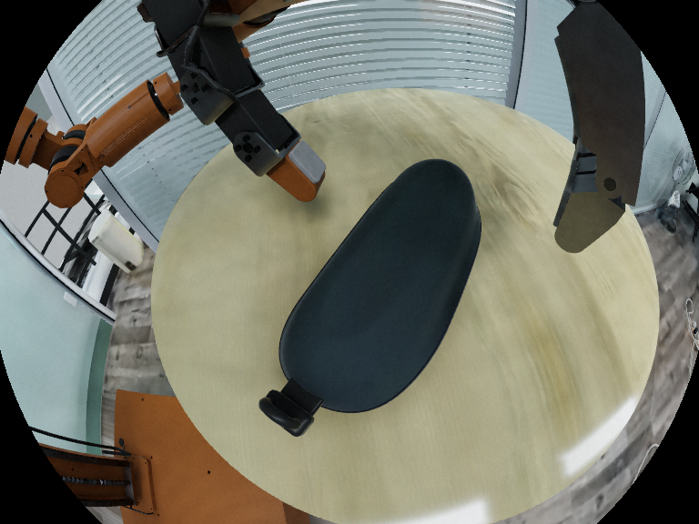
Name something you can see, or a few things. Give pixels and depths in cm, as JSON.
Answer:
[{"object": "black glasses case", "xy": [434, 247], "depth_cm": 10.3}, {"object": "off-white container", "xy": [128, 250], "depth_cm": 115.6}]

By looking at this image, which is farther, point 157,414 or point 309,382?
point 157,414

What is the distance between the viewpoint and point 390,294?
0.295 feet

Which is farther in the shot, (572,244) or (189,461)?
(189,461)

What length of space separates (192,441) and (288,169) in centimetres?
67.6

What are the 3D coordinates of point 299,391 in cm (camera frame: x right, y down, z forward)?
(-2.0, 5.1, 8.8)

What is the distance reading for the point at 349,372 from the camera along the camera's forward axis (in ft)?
0.263

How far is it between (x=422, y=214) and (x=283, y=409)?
10.3cm

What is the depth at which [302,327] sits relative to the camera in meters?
0.090

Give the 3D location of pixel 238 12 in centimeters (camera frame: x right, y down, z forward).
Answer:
(-6.3, -14.1, 7.8)

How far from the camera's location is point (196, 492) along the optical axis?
33.0cm

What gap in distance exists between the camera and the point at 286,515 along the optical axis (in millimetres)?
317

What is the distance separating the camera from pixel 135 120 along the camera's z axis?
183mm

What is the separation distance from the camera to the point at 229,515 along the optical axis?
303 millimetres

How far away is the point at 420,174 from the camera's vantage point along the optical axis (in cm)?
13.0

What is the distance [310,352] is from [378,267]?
42 mm

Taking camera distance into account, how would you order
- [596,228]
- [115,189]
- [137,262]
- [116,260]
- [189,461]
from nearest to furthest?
[596,228] → [189,461] → [115,189] → [116,260] → [137,262]
